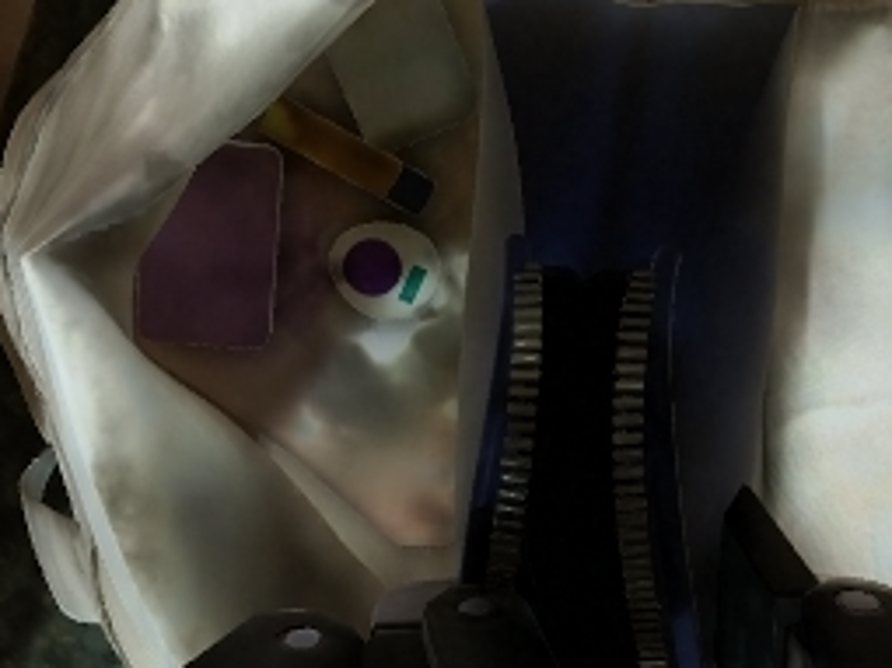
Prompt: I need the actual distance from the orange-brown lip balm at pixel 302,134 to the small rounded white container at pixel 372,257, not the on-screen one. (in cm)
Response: 5.2 centimetres.

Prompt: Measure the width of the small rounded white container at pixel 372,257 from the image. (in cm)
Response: 4.2 centimetres.

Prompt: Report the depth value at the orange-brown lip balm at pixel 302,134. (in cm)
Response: 41.7 centimetres.

